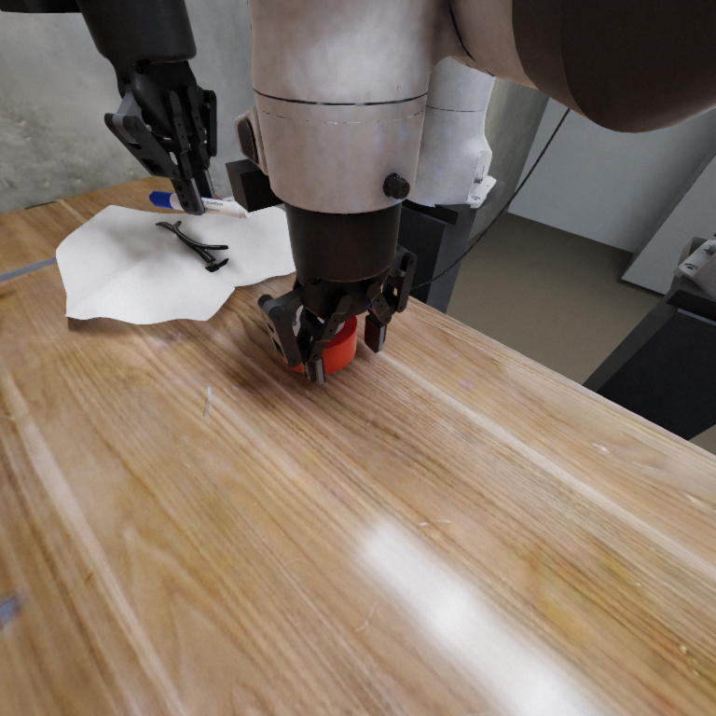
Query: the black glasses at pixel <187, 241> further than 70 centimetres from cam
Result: No
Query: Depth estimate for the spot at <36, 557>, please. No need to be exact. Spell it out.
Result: Twenty-two centimetres
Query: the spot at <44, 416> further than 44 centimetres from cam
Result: No
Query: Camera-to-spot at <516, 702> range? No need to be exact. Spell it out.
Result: Eighteen centimetres
